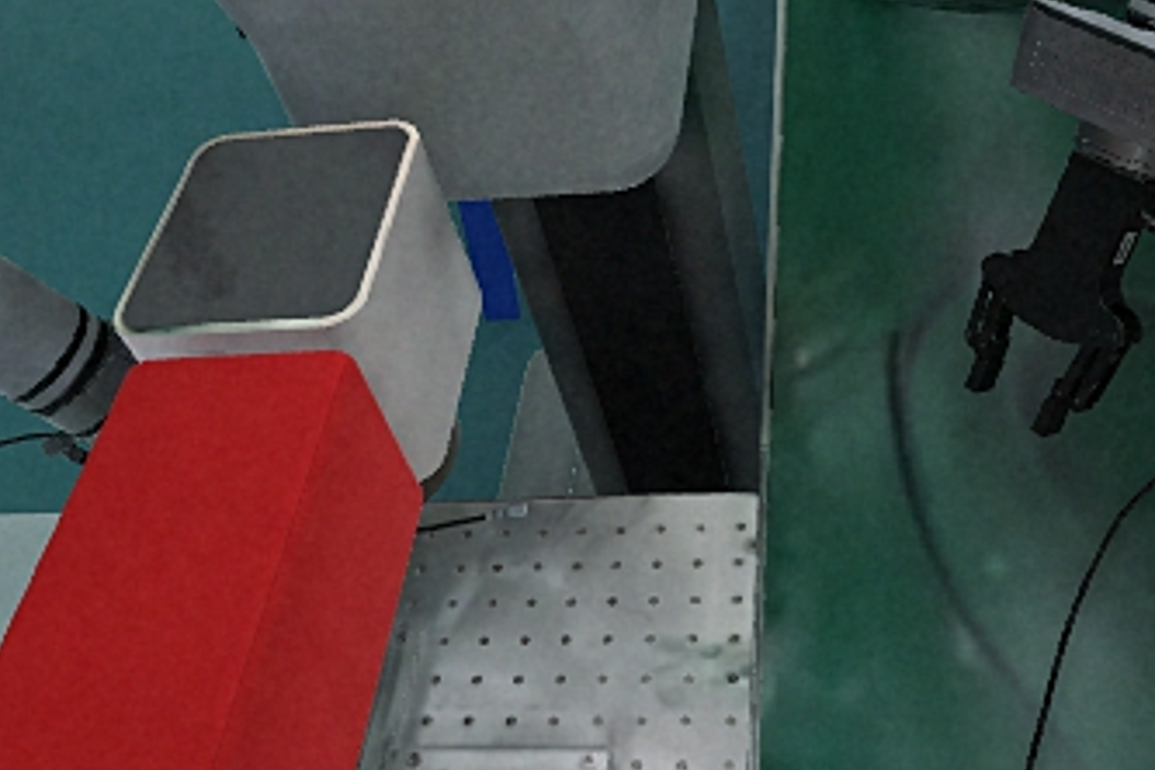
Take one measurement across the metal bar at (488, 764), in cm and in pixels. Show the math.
Actual size: about 12.8 cm
Edges: (385, 764), (609, 764)
Size in pixels = 609 - 385 = 224 px
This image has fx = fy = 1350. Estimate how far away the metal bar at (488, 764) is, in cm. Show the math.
Distance from the camera = focal length * actual size / size in pixels = 1350 * 12.8 / 224 = 77.1 cm
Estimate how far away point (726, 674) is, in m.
0.766
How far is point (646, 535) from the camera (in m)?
0.841
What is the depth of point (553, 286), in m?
1.035
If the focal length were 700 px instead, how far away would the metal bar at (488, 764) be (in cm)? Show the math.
Distance from the camera = focal length * actual size / size in pixels = 700 * 12.8 / 224 = 40.0 cm
